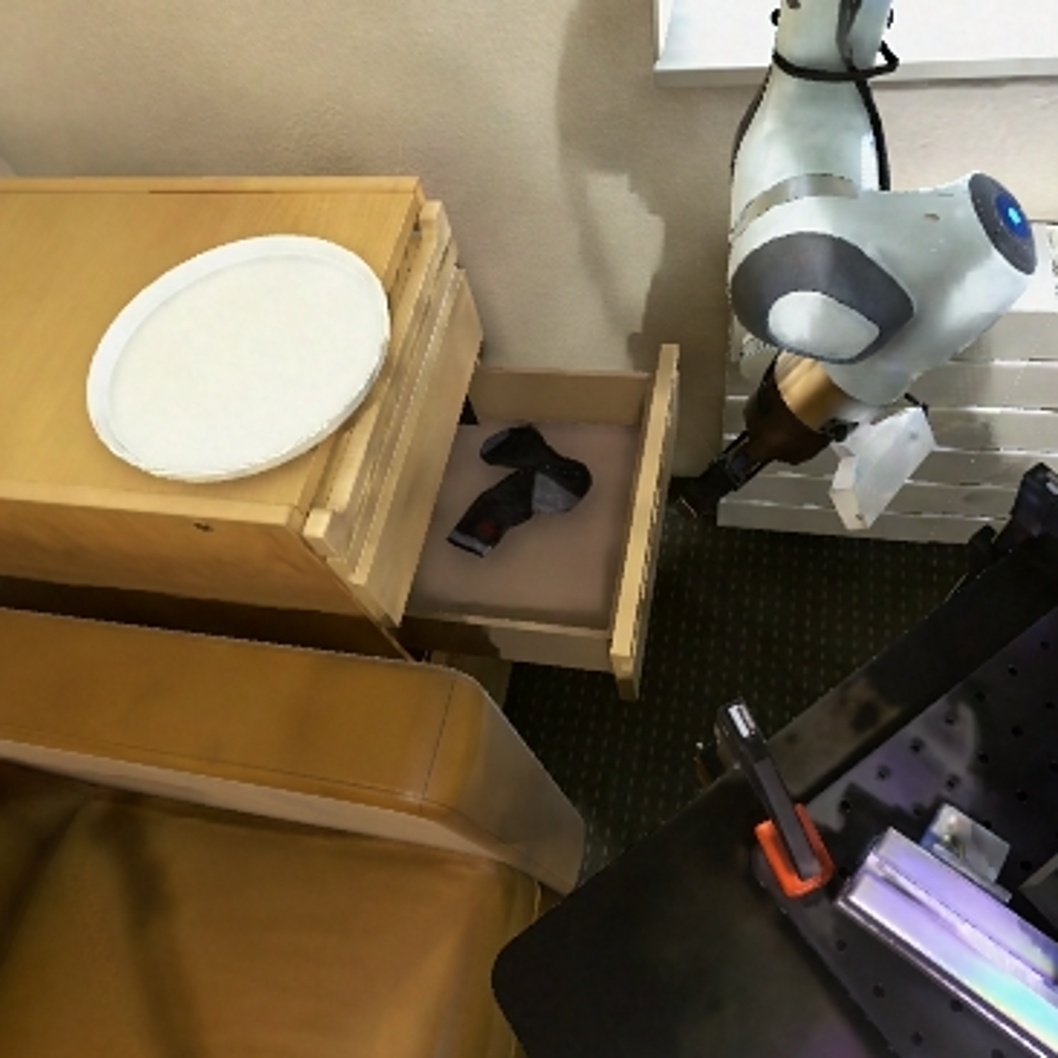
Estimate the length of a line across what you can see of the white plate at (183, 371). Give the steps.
Actual size ≈ 26.6 cm
Opposite edges: (95, 431), (381, 288)
Size in the image = √((381 - 95)² + (431 - 288)²) = 320 px
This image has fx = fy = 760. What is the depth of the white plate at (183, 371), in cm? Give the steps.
Depth = focal length · actual size / size in the image = 760 · 26.6 / 320 = 63.2 cm
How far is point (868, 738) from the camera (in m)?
0.447
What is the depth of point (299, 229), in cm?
73.0
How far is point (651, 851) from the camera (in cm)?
43.9
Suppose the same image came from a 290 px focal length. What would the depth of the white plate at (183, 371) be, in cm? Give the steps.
Depth = focal length · actual size / size in the image = 290 · 26.6 / 320 = 24.1 cm
